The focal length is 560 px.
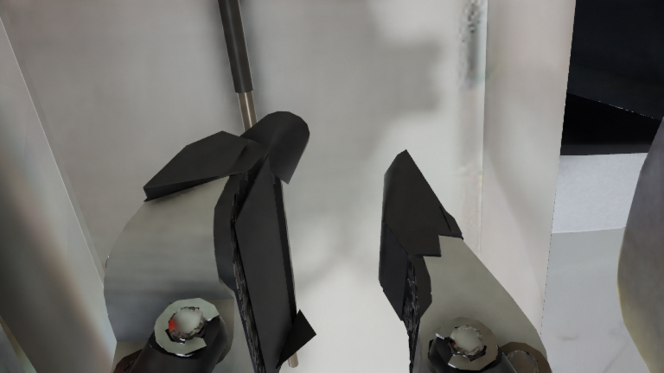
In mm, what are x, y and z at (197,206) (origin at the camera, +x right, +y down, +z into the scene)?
(-21, 3, 86)

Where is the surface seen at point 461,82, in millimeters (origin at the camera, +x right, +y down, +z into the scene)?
(40, -32, 173)

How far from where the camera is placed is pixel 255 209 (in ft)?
0.306

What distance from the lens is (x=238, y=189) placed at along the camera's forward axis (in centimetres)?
8.9

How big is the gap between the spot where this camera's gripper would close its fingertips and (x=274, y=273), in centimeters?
3.1

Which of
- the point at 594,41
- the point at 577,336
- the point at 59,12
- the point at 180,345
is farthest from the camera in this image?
the point at 577,336

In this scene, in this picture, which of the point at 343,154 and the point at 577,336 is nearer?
the point at 343,154

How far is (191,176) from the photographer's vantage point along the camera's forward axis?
0.087 meters

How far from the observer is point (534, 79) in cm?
14.6

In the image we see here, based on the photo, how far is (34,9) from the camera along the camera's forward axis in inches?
5.58

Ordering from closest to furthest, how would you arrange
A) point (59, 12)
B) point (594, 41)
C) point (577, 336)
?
point (59, 12)
point (594, 41)
point (577, 336)

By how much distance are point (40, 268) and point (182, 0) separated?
7.6cm

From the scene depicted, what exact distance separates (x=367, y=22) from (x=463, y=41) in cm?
3.0

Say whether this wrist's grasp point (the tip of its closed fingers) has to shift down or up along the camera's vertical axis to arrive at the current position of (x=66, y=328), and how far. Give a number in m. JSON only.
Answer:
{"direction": "down", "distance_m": 0.037}

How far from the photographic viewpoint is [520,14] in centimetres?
14.7

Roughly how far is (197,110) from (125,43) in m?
0.026

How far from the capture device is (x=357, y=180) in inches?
7.18

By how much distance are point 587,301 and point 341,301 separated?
4.306 feet

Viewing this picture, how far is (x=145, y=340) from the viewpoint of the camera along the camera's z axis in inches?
3.61

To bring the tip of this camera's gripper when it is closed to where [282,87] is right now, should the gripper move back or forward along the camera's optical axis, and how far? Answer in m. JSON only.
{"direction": "forward", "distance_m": 0.031}

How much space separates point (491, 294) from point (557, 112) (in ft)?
0.202

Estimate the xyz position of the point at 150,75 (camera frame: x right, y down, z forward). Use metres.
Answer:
(-0.050, -0.031, 0.155)

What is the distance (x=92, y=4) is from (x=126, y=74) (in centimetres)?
1.9

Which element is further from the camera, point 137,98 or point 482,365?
point 137,98

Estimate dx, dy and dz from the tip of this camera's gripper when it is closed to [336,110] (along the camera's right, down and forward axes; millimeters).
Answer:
(-1, -22, 38)

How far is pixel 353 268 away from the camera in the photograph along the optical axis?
0.199 m

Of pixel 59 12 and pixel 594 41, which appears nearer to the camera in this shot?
pixel 59 12
